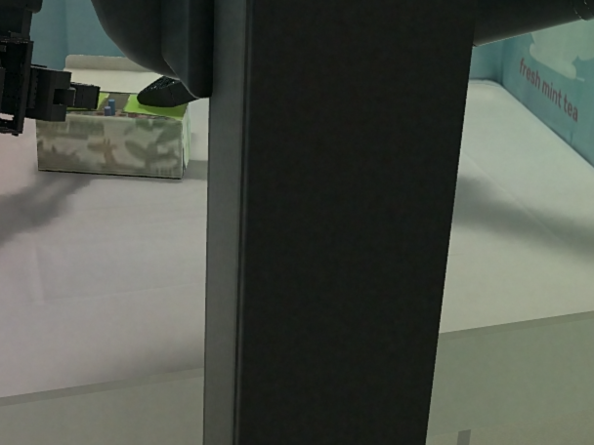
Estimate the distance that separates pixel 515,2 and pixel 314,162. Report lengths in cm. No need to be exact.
Best guess: 54 cm.

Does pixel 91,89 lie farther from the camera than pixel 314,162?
yes

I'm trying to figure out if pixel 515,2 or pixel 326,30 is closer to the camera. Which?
The closer one is pixel 326,30.

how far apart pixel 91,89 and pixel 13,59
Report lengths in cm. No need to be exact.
Straight line: 14 cm.

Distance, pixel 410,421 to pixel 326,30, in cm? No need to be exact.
Looks like 31 cm.

